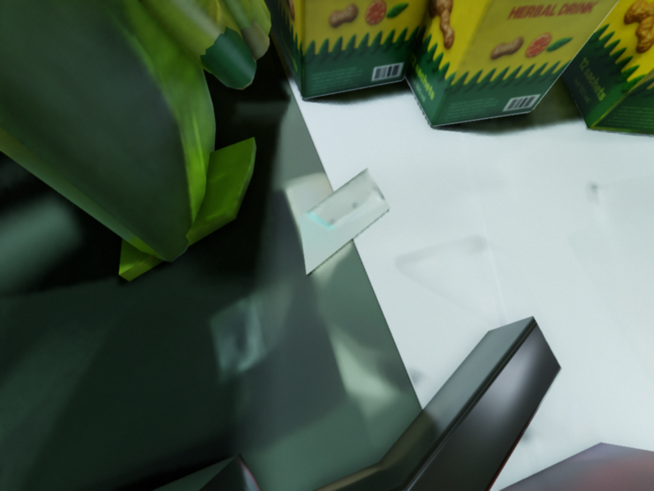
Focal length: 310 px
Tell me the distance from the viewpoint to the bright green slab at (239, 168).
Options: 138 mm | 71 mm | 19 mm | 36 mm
138 mm
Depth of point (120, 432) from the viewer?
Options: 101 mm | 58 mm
101 mm
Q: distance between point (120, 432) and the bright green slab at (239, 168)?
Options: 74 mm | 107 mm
107 mm
